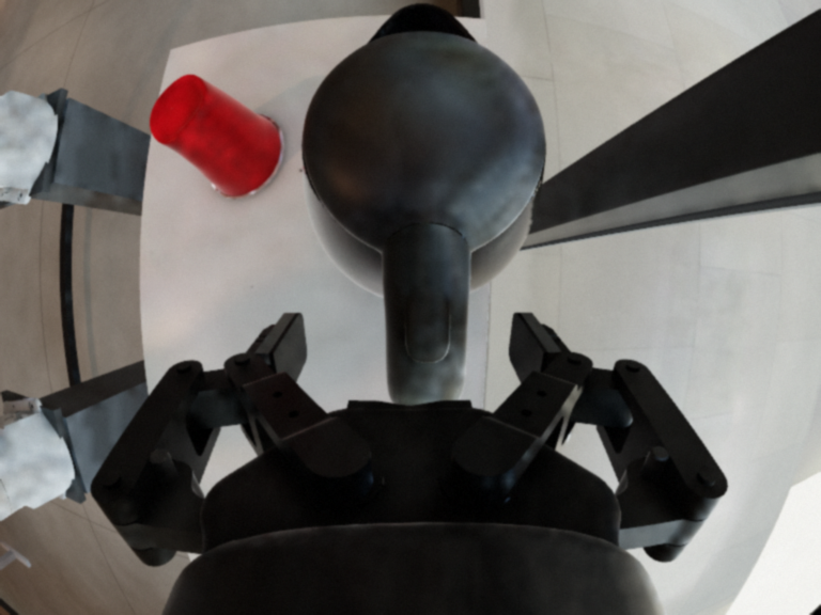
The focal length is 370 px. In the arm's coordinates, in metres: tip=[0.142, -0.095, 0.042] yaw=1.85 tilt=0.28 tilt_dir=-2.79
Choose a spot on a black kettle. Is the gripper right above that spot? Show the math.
Black kettle: pixel (385, 206)
Going straight down, the gripper lands at: (408, 320)
Offset right in the image ≈ -0.009 m
Offset up in the image ≈ 0.049 m
Image right, in the arm's axes = (cos(yaw), sin(yaw)) = (cos(1.85), sin(1.85)) = (-0.276, 0.961)
Image up, in the arm's axes = (-sin(yaw), cos(yaw)) = (-0.961, -0.276)
Move = offset right × image right + offset up × image up = -0.009 × (-0.276, 0.961) + 0.049 × (-0.961, -0.276) = (-0.045, -0.022) m
New position = tip + move = (0.142, -0.095) + (-0.045, -0.022) = (0.097, -0.117) m
Distance to move = √((-0.045)² + (-0.022)²) = 0.050 m
Lined up (within 0.02 m)? 0.050 ≥ 0.02, so no
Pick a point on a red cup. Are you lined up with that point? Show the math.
Red cup: pixel (244, 144)
Going straight down, the gripper lands at: (408, 320)
Offset right in the image ≈ -0.150 m
Offset up in the image ≈ 0.142 m
Image right, in the arm's axes = (cos(yaw), sin(yaw)) = (cos(1.85), sin(1.85)) = (-0.276, 0.961)
Image up, in the arm's axes = (-sin(yaw), cos(yaw)) = (-0.961, -0.276)
Move = offset right × image right + offset up × image up = -0.150 × (-0.276, 0.961) + 0.142 × (-0.961, -0.276) = (-0.095, -0.183) m
New position = tip + move = (0.142, -0.095) + (-0.095, -0.183) = (0.047, -0.278) m
Distance to move = √((-0.095)² + (-0.183)²) = 0.206 m
Lined up (within 0.02 m)? 0.206 ≥ 0.02, so no
